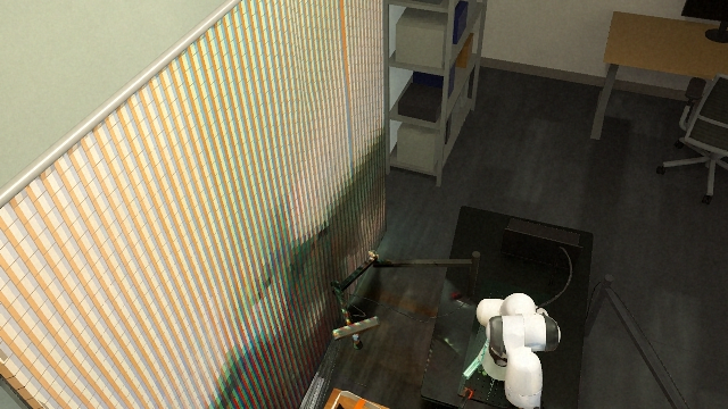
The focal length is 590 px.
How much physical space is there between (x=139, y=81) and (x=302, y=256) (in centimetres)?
135.1

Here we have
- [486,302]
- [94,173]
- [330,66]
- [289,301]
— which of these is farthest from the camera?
[289,301]

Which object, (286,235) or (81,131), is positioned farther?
(286,235)

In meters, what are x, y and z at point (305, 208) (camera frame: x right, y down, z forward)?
(-0.242, 0.016, 2.450)

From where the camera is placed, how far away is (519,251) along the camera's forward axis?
2.78 metres

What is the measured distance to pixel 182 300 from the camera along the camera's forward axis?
1754mm

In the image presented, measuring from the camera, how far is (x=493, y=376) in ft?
7.67

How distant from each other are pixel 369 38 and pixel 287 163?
83.5 centimetres

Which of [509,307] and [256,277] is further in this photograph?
[256,277]

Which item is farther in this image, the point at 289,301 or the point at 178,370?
the point at 289,301

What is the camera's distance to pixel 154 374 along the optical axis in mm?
1690

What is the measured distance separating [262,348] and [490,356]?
91.5cm

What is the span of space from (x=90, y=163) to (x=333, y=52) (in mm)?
1265

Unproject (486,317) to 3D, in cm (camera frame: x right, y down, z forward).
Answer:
(43.8, 40.5, 212.1)

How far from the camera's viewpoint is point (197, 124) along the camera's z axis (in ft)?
5.32

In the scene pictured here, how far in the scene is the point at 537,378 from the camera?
5.744 feet

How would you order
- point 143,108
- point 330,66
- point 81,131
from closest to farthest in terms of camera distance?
point 81,131 < point 143,108 < point 330,66

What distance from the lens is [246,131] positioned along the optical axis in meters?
1.87

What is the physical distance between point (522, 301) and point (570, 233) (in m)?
1.17

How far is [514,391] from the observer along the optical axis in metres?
1.77

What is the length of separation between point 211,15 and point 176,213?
53.5 cm

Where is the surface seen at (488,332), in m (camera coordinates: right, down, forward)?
(0.382, 0.392, 1.816)

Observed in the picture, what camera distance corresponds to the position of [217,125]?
67.52 inches
